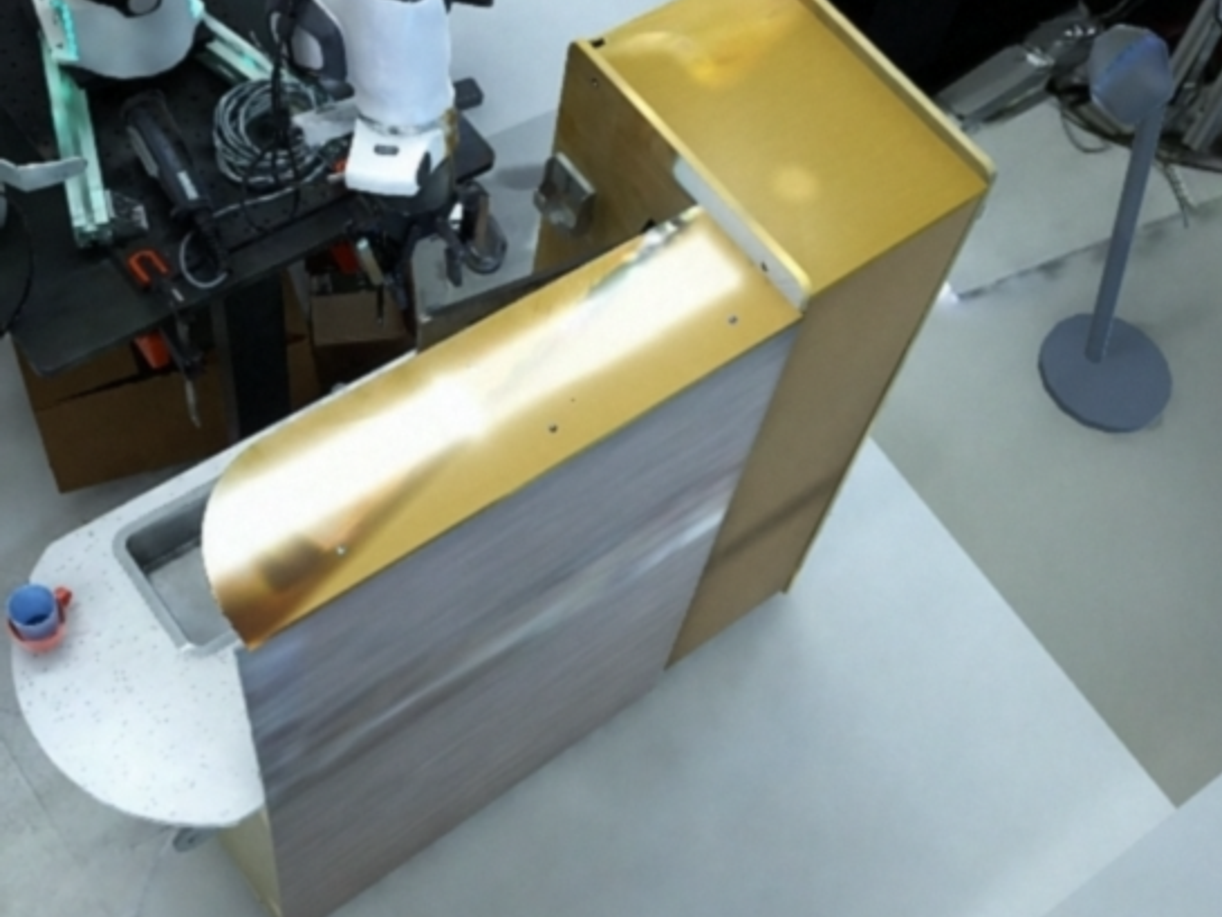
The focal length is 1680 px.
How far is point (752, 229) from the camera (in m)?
1.677
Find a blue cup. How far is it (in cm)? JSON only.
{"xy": [43, 619], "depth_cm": 179.8}
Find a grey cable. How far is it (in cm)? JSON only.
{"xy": [263, 106], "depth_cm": 198.2}
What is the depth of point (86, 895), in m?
2.199
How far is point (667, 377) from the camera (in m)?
1.609
